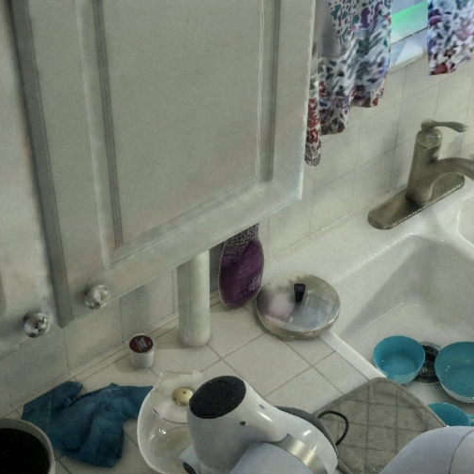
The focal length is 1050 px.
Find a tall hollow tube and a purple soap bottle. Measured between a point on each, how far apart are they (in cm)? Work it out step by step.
Tall hollow tube: at (188, 309), depth ≈ 178.9 cm
Purple soap bottle: at (233, 274), depth ≈ 185.6 cm
Difference across the image ≈ 9.5 cm
Depth difference = 185.6 − 178.9 = 6.7 cm
Total distance = √(difference across the image² + depth difference²) = √(9.5² + 6.7²) = 11.6 cm
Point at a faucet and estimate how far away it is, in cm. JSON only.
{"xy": [426, 163], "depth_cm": 207.6}
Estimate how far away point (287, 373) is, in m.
1.825
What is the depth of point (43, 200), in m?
1.101
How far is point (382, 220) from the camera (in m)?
2.115
